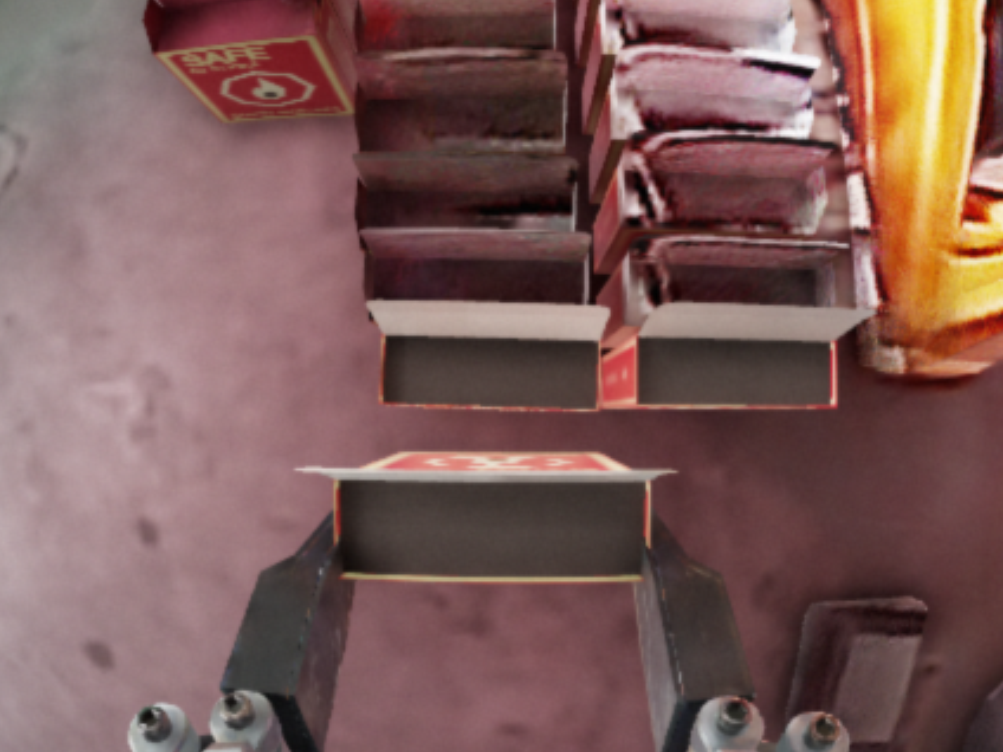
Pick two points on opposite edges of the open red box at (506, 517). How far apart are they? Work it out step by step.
Actual size ≈ 6.0 cm
Edges: (333, 515), (650, 520)
Size in pixels = √((650 − 333)² + (520 − 515)²) = 317 px
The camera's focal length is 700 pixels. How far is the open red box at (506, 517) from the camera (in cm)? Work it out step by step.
Depth = focal length × actual size ÷ size in pixels = 700 × 6.0 ÷ 317 = 13.2 cm
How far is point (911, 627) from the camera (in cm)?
24.1
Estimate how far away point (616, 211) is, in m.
0.20
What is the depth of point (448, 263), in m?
0.20
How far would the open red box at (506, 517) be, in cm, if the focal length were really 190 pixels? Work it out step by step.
Depth = focal length × actual size ÷ size in pixels = 190 × 6.0 ÷ 317 = 3.6 cm
